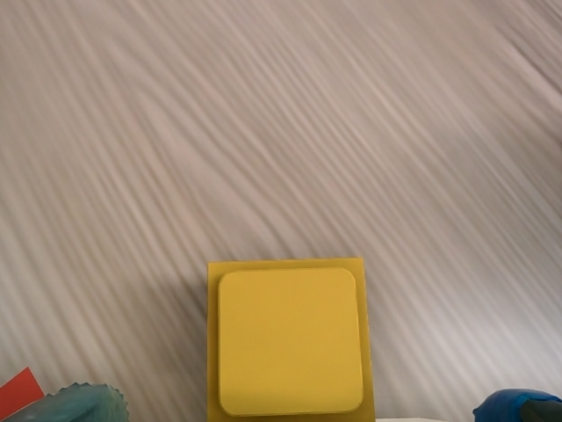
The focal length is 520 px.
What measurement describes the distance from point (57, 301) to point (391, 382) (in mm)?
90

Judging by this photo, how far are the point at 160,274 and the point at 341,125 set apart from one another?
0.217 feet

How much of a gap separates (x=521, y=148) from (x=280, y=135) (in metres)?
0.07

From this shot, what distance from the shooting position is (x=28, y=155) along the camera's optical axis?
0.15 metres

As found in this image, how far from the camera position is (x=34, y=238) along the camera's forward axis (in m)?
0.14

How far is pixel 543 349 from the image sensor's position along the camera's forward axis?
13.4 centimetres

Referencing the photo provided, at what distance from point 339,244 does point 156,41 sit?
8.3 cm

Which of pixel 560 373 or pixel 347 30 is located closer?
pixel 560 373

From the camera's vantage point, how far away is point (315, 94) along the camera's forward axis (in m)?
0.15

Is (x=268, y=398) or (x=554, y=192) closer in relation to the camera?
(x=268, y=398)

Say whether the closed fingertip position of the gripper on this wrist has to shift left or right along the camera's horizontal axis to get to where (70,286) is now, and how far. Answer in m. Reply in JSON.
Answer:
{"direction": "left", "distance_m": 0.061}

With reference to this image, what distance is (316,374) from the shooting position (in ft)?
0.31

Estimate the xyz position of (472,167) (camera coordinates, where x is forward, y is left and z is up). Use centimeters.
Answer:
(14.6, -5.4, 1.2)

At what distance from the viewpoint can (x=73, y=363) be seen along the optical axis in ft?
0.44

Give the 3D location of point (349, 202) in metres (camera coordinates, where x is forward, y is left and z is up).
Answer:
(0.144, -0.019, 0.002)

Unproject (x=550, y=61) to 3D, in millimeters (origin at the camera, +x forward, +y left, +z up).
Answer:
(155, -81, 45)

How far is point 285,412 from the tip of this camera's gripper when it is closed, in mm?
9

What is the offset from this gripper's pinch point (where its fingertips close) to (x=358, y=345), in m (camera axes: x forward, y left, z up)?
(0.008, -0.010, 0.004)

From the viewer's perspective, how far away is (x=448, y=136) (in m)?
0.15

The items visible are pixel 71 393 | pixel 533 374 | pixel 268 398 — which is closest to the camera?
pixel 71 393

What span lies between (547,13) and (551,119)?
3.5 cm

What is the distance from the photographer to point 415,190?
145mm

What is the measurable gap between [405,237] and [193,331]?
62mm

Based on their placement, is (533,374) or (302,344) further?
(533,374)

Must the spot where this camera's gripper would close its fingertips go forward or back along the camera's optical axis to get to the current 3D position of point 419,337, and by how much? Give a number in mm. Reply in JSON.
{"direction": "forward", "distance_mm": 46}

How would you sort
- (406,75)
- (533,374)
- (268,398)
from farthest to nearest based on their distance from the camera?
(406,75)
(533,374)
(268,398)

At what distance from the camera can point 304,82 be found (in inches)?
6.04
